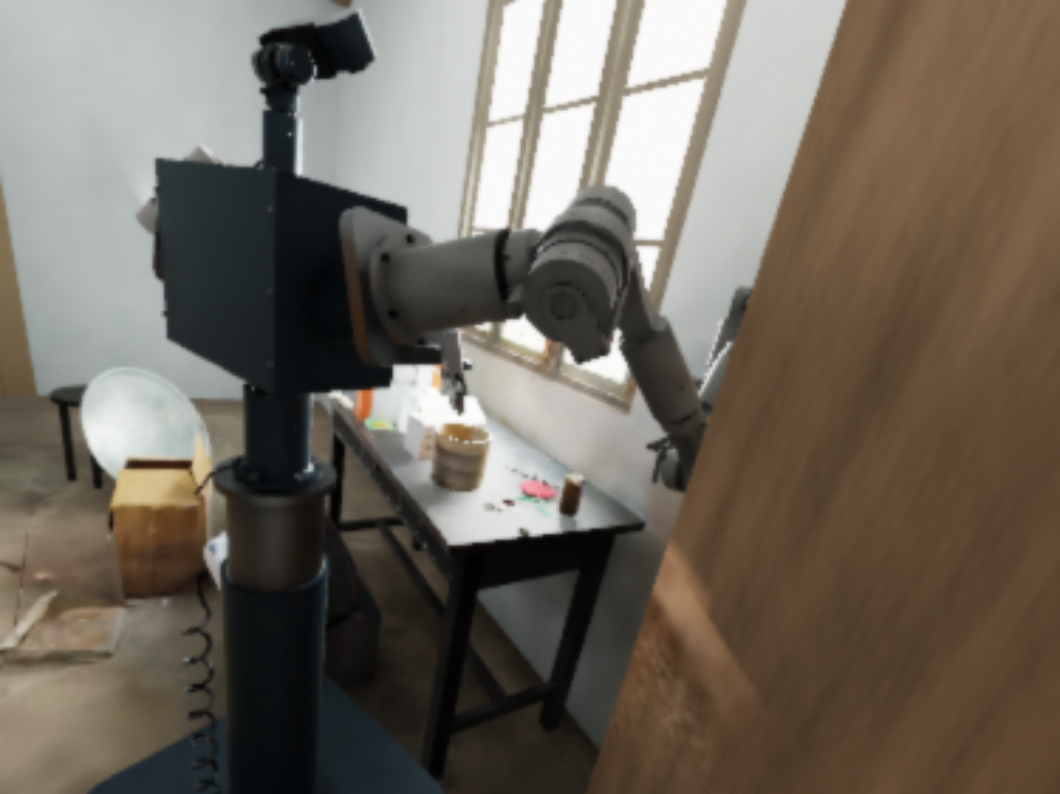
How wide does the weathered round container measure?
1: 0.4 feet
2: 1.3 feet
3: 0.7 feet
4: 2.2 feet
1: 0.4 feet

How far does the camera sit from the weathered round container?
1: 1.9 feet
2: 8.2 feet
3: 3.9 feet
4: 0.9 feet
3: 3.9 feet

